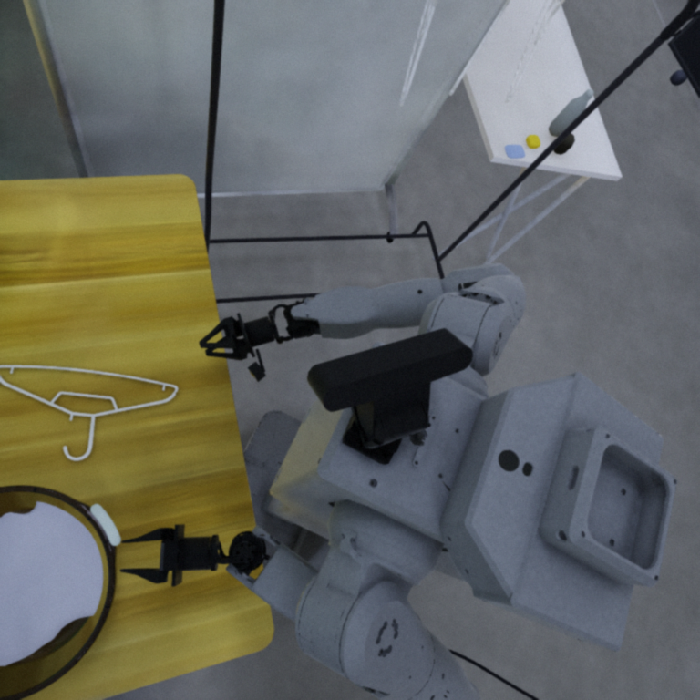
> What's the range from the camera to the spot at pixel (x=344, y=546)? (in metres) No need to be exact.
0.70 m
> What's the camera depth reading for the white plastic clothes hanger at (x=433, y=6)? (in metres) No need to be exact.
1.07 m
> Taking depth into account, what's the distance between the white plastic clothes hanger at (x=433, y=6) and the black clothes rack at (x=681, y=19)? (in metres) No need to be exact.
0.59 m
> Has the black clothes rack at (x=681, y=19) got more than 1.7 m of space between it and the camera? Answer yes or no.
No
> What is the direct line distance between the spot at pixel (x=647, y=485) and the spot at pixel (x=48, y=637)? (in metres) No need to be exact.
1.07 m
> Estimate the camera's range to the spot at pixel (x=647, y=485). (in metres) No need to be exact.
0.65 m
